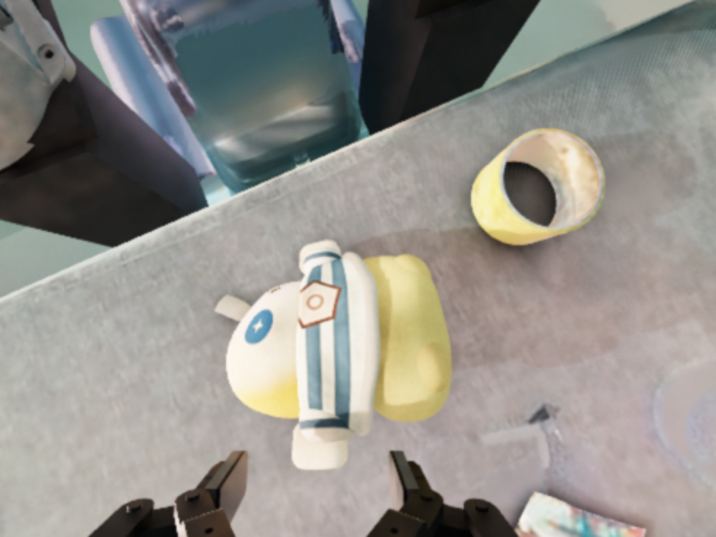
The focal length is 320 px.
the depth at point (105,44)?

64.3 centimetres

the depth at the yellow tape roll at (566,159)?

28.4 centimetres

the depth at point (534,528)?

26.6 centimetres

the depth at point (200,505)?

11.1 centimetres

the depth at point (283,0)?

32.9 centimetres

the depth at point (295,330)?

19.2 centimetres

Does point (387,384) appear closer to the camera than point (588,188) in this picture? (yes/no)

yes

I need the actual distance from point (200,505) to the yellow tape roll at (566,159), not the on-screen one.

34.4 centimetres

